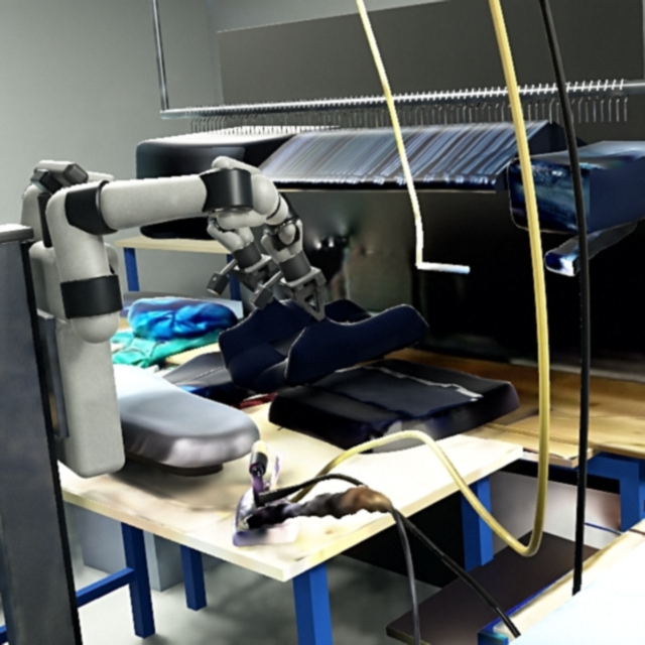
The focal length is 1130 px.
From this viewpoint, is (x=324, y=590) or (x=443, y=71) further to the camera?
(x=443, y=71)

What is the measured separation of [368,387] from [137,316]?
1.176 m

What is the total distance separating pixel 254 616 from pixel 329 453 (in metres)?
1.084

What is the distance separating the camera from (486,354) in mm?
2912

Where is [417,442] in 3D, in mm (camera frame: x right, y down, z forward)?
(187, 237, 2217)

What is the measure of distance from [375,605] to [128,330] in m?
1.174

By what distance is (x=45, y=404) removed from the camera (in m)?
1.977

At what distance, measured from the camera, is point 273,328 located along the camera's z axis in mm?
2440

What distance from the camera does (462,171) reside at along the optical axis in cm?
213.3

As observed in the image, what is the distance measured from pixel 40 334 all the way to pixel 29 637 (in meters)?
0.545

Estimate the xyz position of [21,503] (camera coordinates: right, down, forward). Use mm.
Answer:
(-526, 316, 1970)

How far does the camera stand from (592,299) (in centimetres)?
265.2

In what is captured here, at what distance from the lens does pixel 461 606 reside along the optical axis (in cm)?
205.2

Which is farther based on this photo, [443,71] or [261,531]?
[443,71]

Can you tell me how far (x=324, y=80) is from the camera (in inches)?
123.04

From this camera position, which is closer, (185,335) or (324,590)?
(324,590)

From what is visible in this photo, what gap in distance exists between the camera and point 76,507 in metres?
3.505
